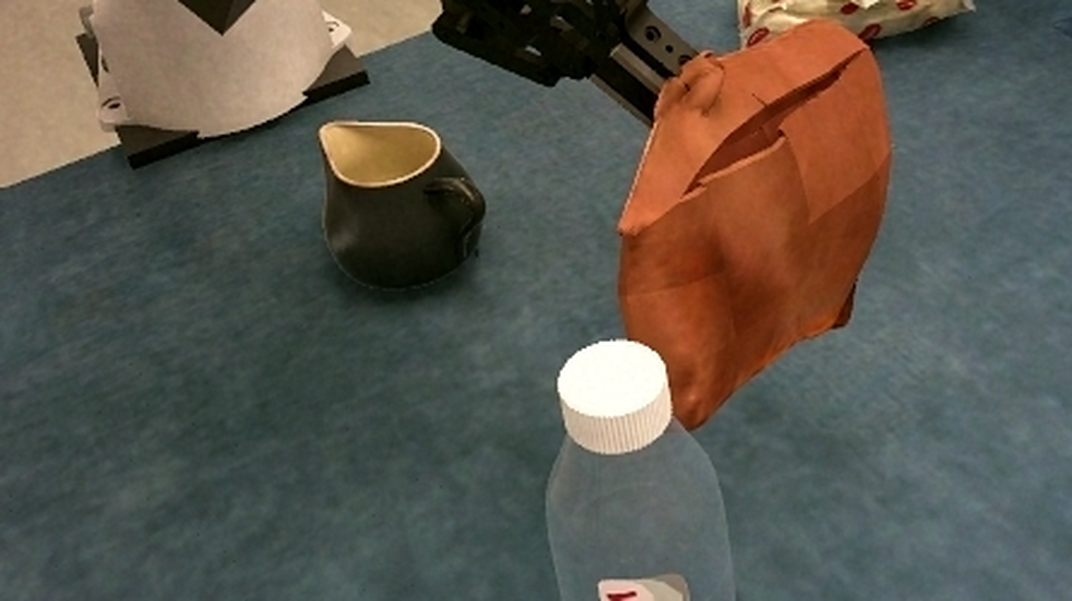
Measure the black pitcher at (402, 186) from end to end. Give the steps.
Physical size ~ 9.7 cm
Edges: (399, 123), (407, 288)
Apparent size = sqrt((407 - 399)**2 + (288 - 123)**2) = 165 px
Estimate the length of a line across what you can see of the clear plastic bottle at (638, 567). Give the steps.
Physical size ~ 5.3 cm
Edges: (558, 577), (730, 556)
Apparent size = sqrt((730 - 558)**2 + (577 - 556)**2) = 173 px
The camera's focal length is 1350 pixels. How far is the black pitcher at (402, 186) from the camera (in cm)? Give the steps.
Distance from the camera = focal length * physical size / apparent size = 1350 * 9.7 / 165 = 79.4 cm
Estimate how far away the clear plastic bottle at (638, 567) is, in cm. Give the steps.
Distance from the camera = focal length * physical size / apparent size = 1350 * 5.3 / 173 = 41.4 cm
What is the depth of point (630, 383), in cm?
37.7
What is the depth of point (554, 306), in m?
0.741
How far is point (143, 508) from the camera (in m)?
0.662
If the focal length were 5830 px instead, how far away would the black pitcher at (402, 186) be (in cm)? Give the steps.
Distance from the camera = focal length * physical size / apparent size = 5830 * 9.7 / 165 = 342.7 cm
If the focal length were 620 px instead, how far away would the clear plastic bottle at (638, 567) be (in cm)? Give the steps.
Distance from the camera = focal length * physical size / apparent size = 620 * 5.3 / 173 = 19.0 cm
